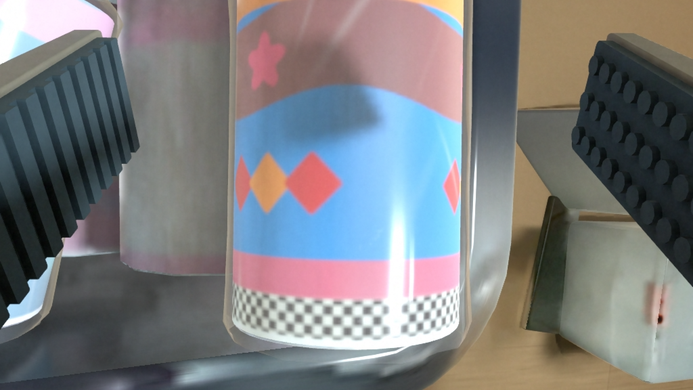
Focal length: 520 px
Input: alignment move for the patterned cylinder at x=383, y=210?
Output: 0.3 inches to the right; 1.4 inches down
Input: The gripper needs to line up with the spot at x=104, y=205; what side-to-side move does that take?
Output: 3.8 inches to the left
Input: For alignment with the spot at x=460, y=355, is a rightward move of the end effector required? Return a boolean.
Output: true
Input: Left or right of the gripper: the spot at x=490, y=64?
Output: right
